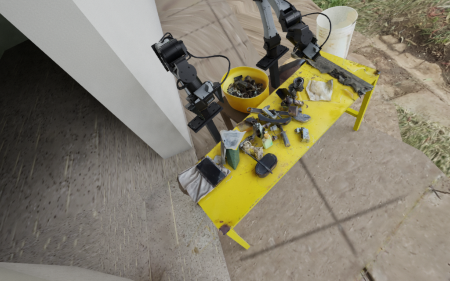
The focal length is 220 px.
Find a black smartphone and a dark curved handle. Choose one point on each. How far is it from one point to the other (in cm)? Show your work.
Black smartphone: pixel (208, 169), depth ≈ 105.1 cm
Dark curved handle: pixel (285, 120), depth ≈ 105.1 cm
Offset across the image ≈ 42.7 cm
Depth offset = 105.1 - 105.1 = 0.0 cm
Distance = √(offset across the image² + depth offset²) = √(42.7² + 0.0²) = 42.7 cm
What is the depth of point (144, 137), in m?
1.557
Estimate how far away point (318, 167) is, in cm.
146.4
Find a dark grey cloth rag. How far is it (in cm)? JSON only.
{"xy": [352, 82], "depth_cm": 109.9}
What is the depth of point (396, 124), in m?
1.698
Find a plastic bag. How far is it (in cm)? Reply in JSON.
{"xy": [321, 92], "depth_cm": 111.8}
